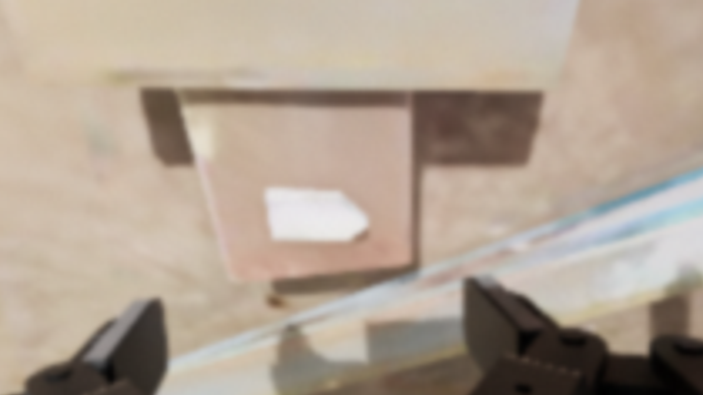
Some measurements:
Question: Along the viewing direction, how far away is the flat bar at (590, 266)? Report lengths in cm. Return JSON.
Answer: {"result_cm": 25.4}

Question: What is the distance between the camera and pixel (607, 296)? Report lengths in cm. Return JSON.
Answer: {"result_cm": 26.7}

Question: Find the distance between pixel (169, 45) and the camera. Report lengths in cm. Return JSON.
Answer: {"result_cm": 13.9}

